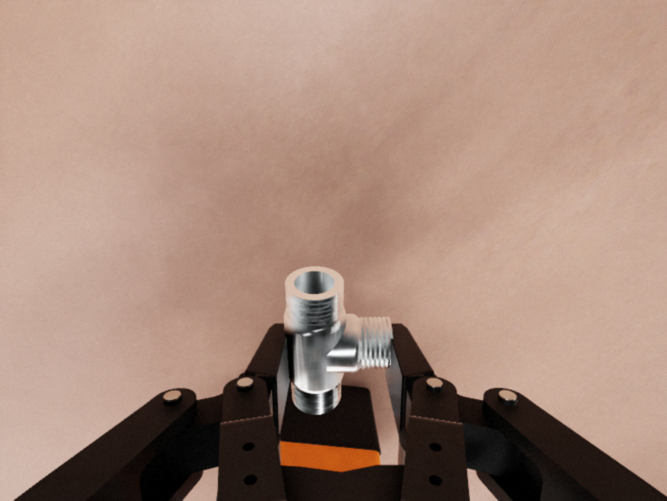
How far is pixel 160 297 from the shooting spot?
19.8 centimetres

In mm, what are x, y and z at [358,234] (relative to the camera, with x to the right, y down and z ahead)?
(11, -7, 187)

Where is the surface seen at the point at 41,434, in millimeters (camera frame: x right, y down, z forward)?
(-173, 108, 240)

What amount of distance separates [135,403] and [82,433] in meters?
0.04

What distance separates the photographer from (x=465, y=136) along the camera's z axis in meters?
0.17

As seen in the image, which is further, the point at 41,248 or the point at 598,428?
the point at 598,428

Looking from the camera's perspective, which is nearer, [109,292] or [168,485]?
[168,485]

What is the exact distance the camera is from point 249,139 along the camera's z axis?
0.16m

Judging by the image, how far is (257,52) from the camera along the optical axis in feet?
0.49

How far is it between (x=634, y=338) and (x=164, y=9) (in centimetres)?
27.9

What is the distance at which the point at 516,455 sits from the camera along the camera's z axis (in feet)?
0.35

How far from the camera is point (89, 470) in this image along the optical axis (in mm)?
86

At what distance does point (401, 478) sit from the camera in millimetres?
85

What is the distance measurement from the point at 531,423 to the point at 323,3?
14.5cm

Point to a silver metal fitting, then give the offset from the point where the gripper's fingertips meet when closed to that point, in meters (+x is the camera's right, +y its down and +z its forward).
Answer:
(314, 376), offset (-0.009, 0.007, -0.015)

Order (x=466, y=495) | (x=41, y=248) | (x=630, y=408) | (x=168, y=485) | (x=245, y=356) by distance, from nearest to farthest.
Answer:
1. (x=466, y=495)
2. (x=168, y=485)
3. (x=41, y=248)
4. (x=245, y=356)
5. (x=630, y=408)

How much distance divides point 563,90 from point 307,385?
152 mm

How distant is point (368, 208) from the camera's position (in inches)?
7.13
